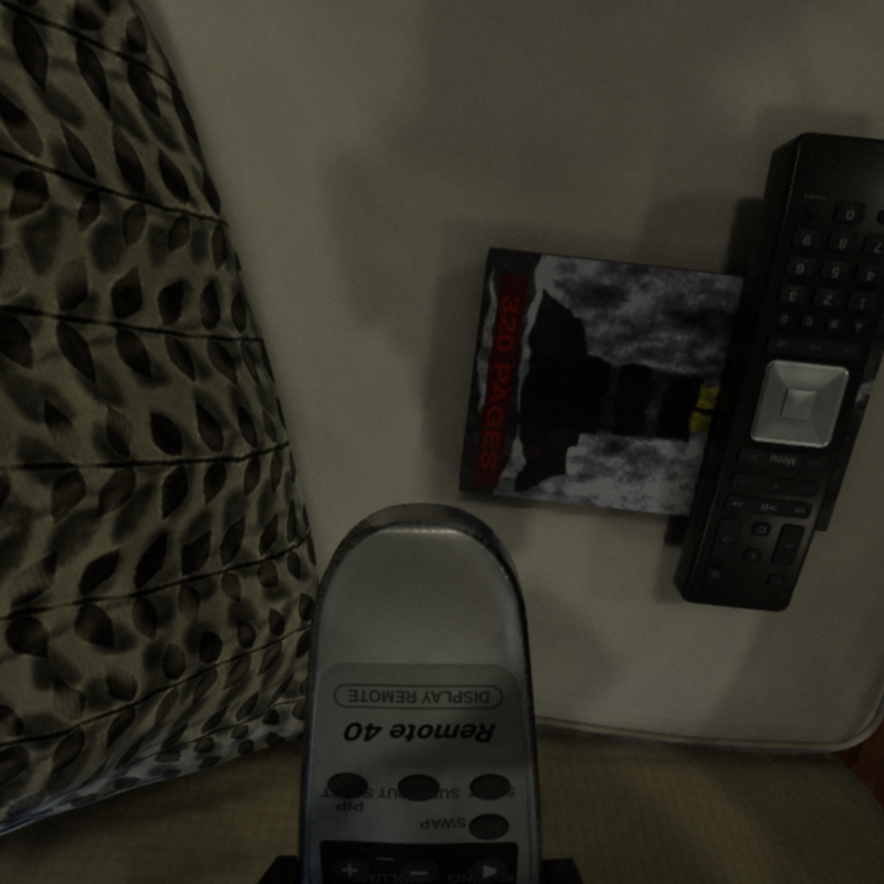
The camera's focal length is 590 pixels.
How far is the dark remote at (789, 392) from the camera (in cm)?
22.6
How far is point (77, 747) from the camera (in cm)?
21.3
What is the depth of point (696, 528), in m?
0.26
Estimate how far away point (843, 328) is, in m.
0.23
